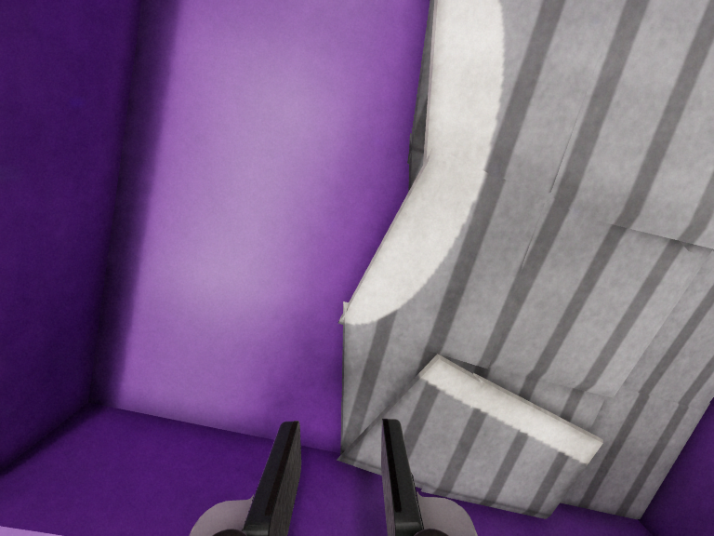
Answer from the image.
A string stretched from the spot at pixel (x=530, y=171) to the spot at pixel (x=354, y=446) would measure 15.5 cm.
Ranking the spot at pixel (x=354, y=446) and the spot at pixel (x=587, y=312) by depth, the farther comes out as the spot at pixel (x=354, y=446).
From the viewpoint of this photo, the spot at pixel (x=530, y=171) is 11.7 cm away.
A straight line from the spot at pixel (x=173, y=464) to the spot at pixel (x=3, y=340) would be 8.2 cm long.
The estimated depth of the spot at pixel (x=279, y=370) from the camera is 15.3 cm.
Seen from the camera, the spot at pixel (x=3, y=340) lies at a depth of 9.9 cm.
